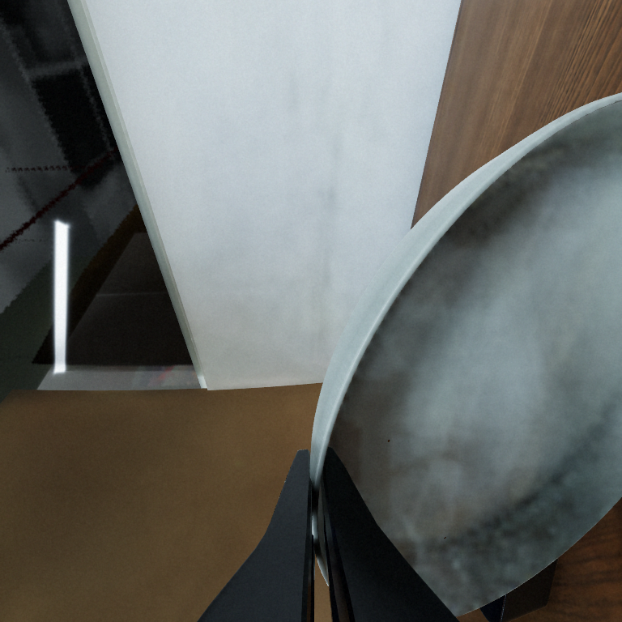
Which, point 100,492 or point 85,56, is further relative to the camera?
point 100,492

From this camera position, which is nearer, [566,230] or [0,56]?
[566,230]

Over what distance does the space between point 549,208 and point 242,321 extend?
0.518 metres

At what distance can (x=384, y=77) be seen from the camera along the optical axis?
0.364 metres

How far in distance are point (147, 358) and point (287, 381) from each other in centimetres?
28.4

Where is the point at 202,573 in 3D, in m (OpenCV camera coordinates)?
(-0.151, 0.367, 0.467)

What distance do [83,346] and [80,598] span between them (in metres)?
0.391

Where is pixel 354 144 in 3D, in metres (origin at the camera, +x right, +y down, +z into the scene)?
(0.053, -0.202, 0.407)

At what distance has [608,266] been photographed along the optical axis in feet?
0.404

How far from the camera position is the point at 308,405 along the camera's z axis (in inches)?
26.34

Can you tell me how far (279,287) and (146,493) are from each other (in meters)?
0.397

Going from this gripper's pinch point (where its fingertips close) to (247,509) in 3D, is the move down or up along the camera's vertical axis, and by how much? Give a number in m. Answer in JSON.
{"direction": "down", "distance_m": 0.268}

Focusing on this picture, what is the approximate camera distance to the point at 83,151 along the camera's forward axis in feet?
1.384

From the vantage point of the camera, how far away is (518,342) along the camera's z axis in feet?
0.388

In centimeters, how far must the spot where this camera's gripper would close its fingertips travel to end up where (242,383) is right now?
62.2

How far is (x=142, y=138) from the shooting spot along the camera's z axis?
38.5 centimetres

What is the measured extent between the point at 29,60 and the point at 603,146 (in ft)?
1.705

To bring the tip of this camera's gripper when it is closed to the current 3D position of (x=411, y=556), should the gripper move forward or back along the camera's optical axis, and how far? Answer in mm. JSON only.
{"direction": "forward", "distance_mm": 43}

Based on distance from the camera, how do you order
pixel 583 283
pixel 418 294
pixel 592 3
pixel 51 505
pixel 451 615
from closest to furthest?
pixel 451 615 → pixel 418 294 → pixel 583 283 → pixel 592 3 → pixel 51 505

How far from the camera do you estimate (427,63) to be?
1.179 ft

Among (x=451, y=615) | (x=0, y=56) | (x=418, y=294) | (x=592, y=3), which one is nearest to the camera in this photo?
(x=451, y=615)

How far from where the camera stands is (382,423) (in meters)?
0.106

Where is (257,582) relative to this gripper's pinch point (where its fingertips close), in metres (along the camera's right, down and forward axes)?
(-0.009, -0.008, -0.048)

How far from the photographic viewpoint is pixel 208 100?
36.5cm

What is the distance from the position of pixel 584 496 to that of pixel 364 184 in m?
0.383

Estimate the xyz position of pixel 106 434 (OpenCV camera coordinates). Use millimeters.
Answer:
(-374, 226, 611)

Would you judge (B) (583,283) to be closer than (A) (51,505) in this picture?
Yes
